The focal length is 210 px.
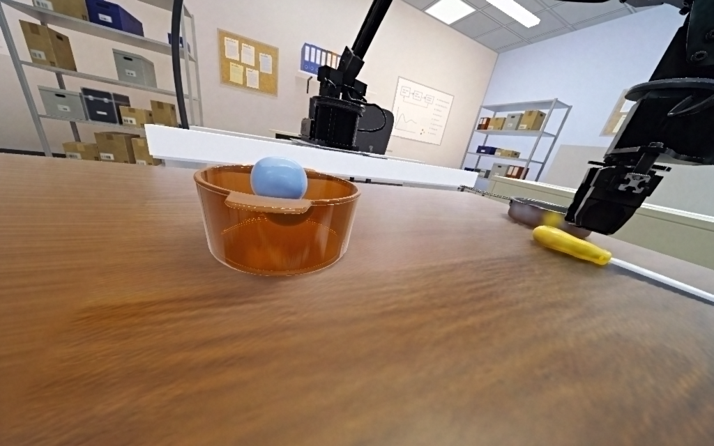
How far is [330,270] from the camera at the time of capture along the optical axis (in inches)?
4.40

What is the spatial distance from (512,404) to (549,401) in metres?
0.014

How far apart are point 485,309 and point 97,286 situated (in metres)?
0.163

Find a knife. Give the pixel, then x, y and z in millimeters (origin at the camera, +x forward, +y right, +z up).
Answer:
(570, 245), at (188, 192, -20)

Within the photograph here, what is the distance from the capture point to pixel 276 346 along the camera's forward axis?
6.8cm

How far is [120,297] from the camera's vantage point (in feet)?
0.248

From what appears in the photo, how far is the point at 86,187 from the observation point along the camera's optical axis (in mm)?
162

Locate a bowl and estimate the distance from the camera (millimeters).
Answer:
(311, 231), 93 millimeters

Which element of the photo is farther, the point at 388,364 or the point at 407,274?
the point at 407,274

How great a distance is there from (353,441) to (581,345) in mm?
105

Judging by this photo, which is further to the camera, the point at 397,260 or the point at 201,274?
the point at 397,260

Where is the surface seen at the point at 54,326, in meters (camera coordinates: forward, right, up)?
(0.063, -0.091, -0.031)

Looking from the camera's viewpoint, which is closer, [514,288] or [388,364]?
[388,364]

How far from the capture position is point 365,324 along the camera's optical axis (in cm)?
8.2

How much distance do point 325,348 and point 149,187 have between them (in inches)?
8.56

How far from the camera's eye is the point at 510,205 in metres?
0.301

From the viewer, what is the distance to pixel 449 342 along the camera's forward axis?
0.264 ft

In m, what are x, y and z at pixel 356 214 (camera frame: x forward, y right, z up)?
(0.205, 0.000, 0.008)

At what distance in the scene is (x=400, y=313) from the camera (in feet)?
0.298
